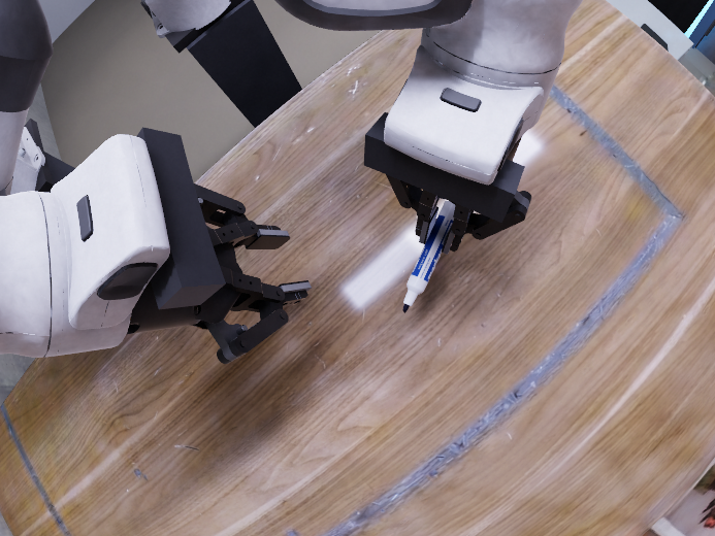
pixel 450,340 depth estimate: 43.7 centimetres
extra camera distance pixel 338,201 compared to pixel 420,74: 28.0 centimetres
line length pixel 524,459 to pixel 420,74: 40.4 centimetres
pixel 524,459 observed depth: 40.0 centimetres
